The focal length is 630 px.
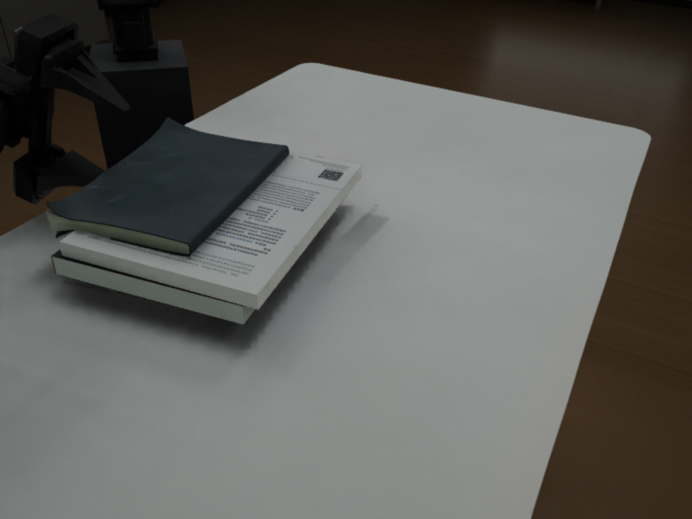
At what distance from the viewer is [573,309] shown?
1.896ft

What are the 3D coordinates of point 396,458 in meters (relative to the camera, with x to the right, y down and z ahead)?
(0.035, 0.138, 0.438)

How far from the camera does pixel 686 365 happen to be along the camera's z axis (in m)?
1.536

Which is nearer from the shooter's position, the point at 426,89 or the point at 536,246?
the point at 536,246

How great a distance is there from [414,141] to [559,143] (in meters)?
0.200

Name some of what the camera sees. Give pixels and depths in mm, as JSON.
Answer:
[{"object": "dark grey book", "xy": [156, 202], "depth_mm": 576}, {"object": "white book", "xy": [280, 211], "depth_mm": 599}]

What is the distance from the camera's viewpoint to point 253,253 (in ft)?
1.765

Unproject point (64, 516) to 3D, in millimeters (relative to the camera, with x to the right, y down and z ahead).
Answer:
(-176, 160, 395)

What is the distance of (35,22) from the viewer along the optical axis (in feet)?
1.831

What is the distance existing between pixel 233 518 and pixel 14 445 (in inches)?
6.57

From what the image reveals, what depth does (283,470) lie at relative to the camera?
0.427m

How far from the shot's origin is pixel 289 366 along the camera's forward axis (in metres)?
0.508

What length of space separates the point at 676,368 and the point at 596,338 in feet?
0.626

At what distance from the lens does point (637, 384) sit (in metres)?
1.479

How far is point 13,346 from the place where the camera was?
20.37 inches

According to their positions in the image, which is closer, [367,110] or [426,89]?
[367,110]

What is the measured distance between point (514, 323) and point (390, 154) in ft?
1.133

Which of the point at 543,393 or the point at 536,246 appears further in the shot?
the point at 536,246
